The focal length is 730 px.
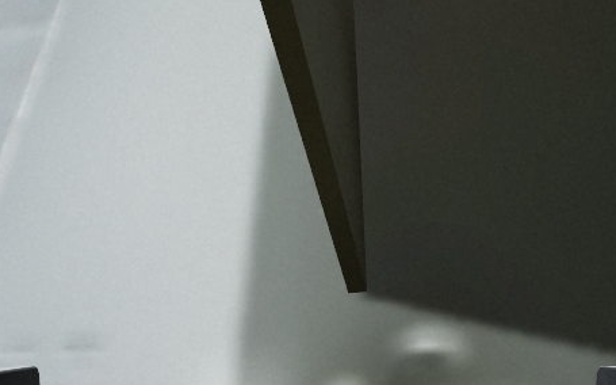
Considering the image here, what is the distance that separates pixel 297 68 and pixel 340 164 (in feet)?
0.457

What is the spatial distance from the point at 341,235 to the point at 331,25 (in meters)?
0.182

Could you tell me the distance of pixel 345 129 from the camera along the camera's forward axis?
663 millimetres

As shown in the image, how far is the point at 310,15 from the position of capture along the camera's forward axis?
1.639 ft

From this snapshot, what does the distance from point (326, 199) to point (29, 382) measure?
1.551 feet

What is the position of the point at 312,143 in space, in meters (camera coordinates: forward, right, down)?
(0.523, 0.003, -0.036)

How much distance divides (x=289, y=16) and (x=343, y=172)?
0.196 m

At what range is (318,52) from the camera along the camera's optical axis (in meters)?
0.523

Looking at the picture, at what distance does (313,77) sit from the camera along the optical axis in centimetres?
47.9

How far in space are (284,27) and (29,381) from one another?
352 millimetres

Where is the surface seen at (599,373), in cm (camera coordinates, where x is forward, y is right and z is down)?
(11.8, 4.6, 2.9)

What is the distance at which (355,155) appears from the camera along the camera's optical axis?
2.401ft

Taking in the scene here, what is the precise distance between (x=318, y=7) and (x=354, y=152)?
199 mm

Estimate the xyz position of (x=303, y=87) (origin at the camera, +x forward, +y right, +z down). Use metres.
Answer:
(0.477, -0.003, -0.069)

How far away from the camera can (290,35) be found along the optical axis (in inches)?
17.38

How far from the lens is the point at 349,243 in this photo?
63.0 centimetres

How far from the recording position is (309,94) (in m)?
0.482

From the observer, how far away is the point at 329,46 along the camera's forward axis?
1.968ft
